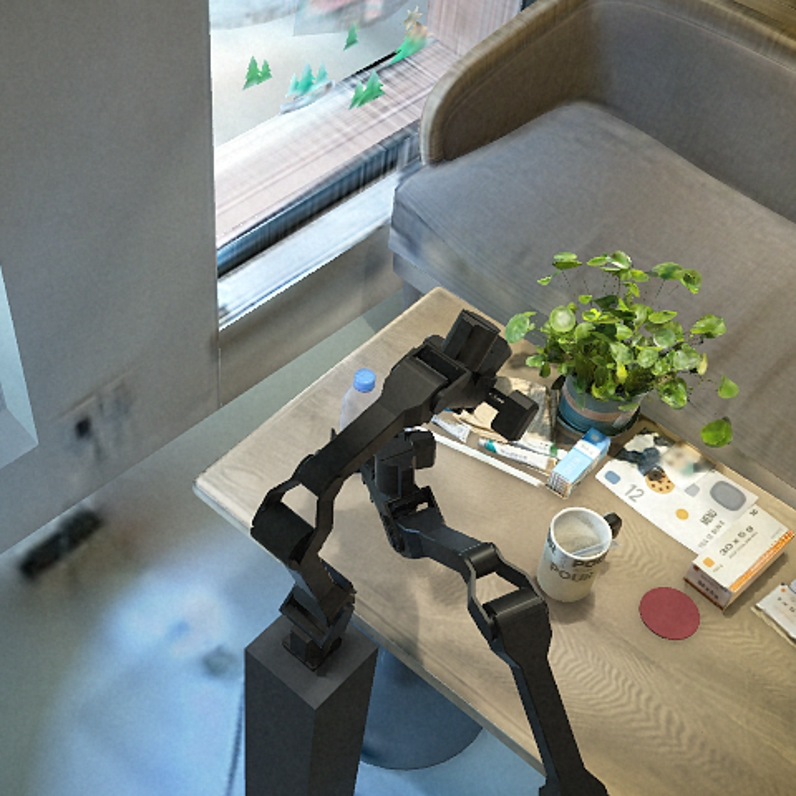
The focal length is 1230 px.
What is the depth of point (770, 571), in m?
1.919
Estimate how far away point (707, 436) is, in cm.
198.6
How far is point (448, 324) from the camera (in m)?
2.238
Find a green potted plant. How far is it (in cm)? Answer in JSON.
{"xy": [591, 362], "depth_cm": 200.3}
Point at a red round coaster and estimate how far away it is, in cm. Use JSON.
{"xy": [665, 622], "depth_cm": 185.0}
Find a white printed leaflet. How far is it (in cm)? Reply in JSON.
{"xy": [639, 471], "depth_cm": 203.3}
